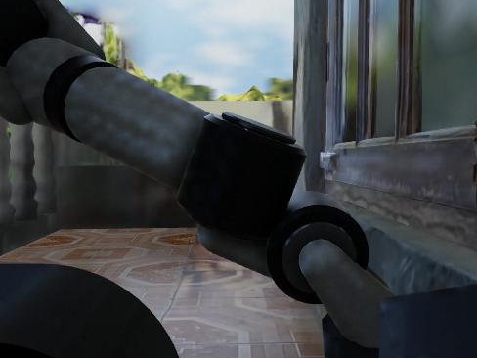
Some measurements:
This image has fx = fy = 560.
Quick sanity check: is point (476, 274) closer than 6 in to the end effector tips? nope
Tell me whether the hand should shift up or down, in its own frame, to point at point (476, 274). down
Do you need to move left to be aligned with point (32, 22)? yep
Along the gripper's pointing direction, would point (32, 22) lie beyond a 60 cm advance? nope
